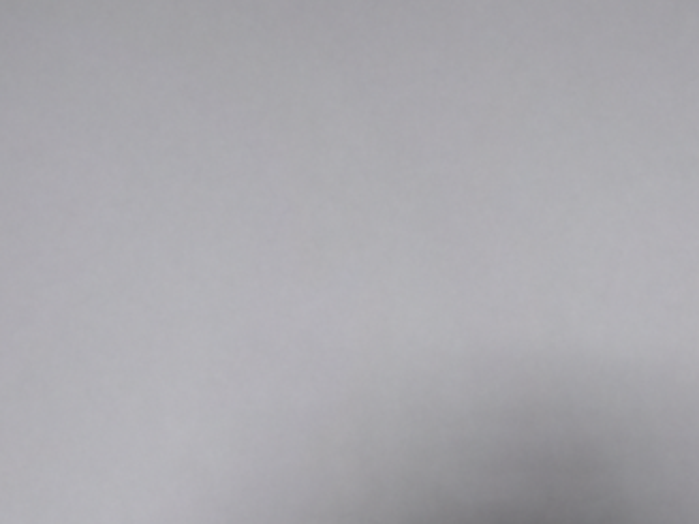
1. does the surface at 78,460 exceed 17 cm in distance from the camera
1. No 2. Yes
2. Yes
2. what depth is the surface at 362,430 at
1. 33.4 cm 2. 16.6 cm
1. 33.4 cm
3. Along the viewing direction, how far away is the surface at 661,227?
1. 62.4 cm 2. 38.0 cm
2. 38.0 cm
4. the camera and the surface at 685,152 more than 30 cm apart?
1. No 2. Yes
2. Yes
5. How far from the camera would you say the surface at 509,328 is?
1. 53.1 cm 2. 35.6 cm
2. 35.6 cm
